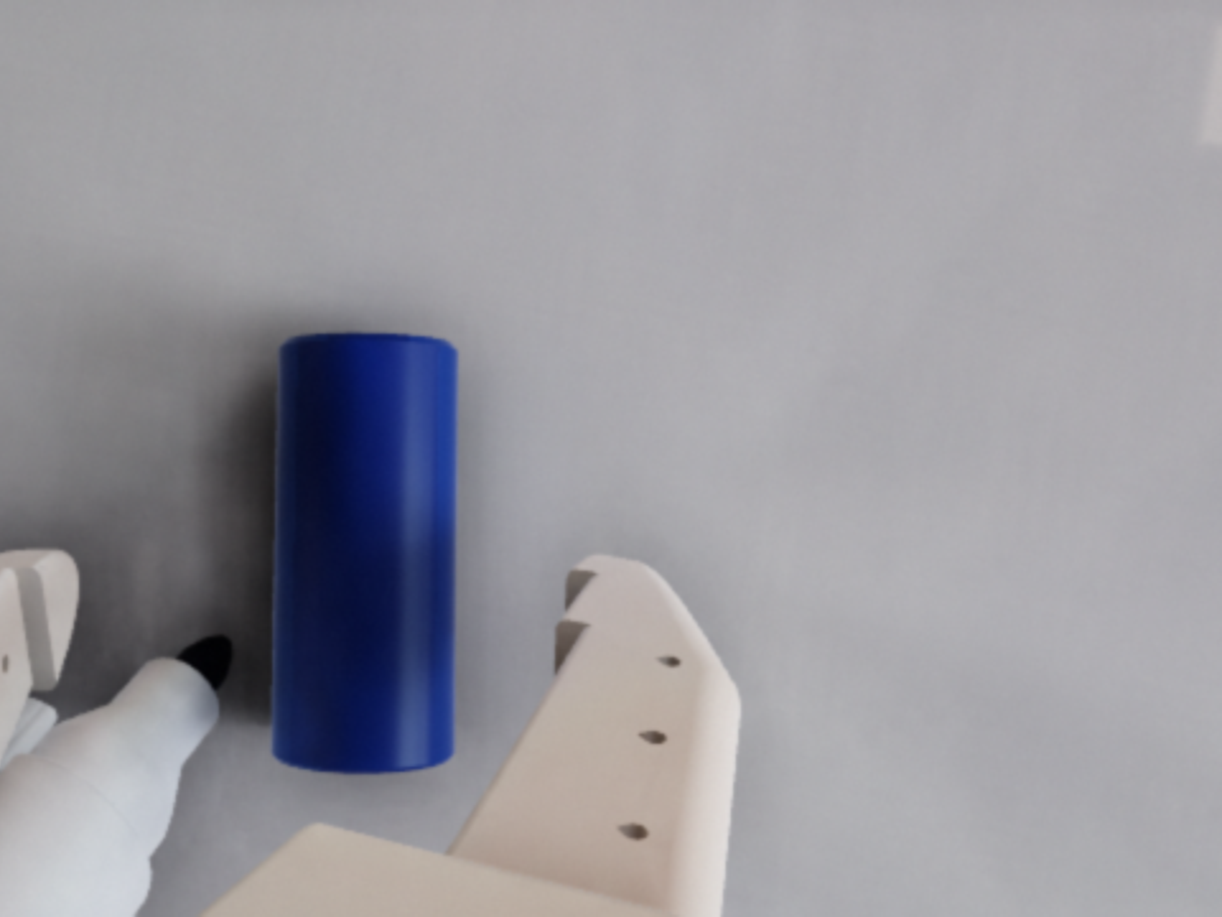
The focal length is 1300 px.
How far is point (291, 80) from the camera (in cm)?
12.8
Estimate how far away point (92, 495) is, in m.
0.127
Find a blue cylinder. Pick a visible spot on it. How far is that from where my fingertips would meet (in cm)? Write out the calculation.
Where the fingertips would meet: at (381, 583), depth: about 12.1 cm
Blue cylinder: at (388, 406), depth: about 11.1 cm
Ahead = object depth - fingertip depth = 11.1 - 12.1 = -1.0 cm
Right of the fingertips: about 0.1 cm
Down from the fingertips: about -1.6 cm
Total distance = sqrt(ahead^2 + right^2 + down^2) = sqrt((-1.0)^2 + 0.1^2 + (-1.6)^2) = 1.9 cm
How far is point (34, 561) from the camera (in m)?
0.106
